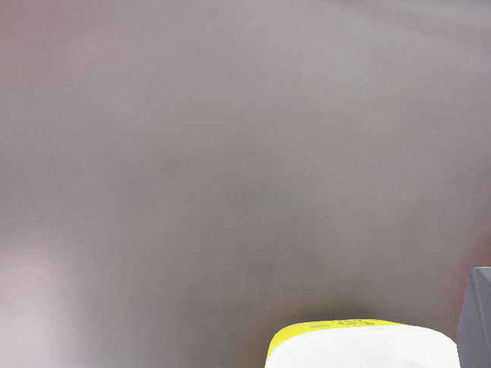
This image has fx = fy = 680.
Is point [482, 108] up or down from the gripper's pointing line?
Down
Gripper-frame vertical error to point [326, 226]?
11.6 cm down
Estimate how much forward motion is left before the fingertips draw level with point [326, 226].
16.4 cm
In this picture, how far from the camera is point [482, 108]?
30.1 cm
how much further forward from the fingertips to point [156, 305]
14.2 cm
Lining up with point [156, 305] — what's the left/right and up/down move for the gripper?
3.9 cm left; 14.1 cm down
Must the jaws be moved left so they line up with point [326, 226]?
Nope
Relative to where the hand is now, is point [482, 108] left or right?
Right
